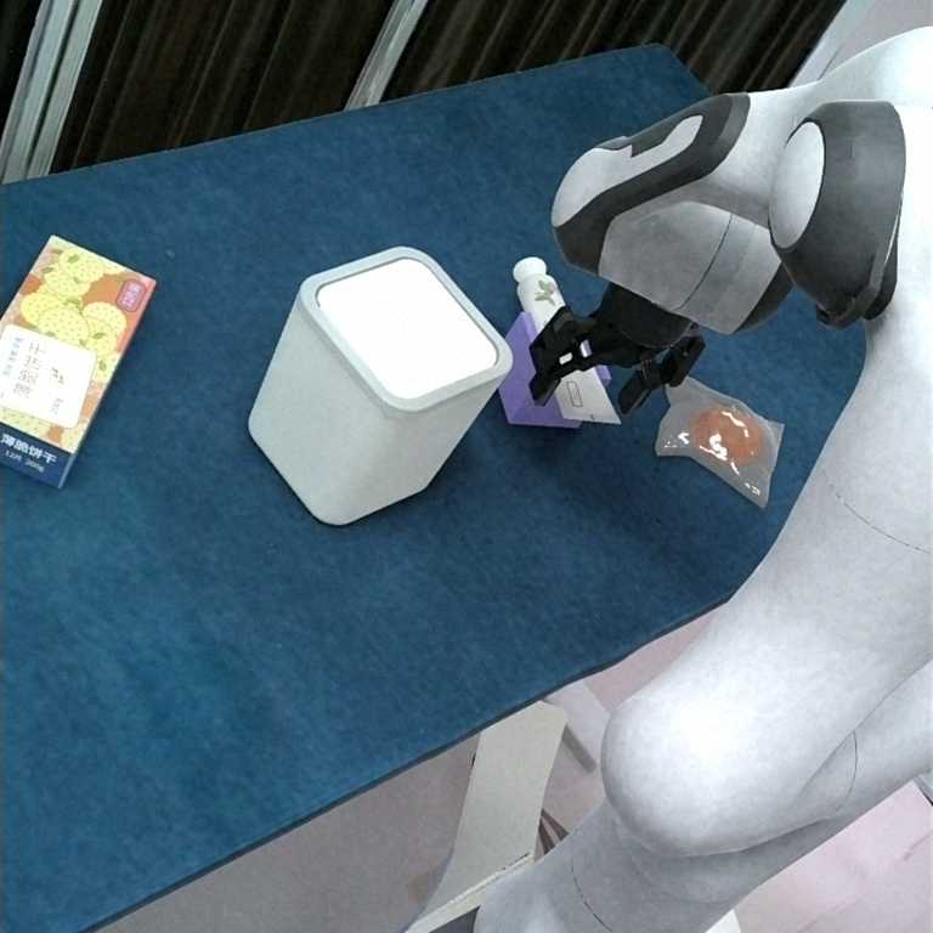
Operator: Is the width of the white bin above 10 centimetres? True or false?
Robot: true
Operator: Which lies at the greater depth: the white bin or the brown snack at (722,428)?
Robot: the brown snack
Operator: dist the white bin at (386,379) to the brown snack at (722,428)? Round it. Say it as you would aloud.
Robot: forty-five centimetres
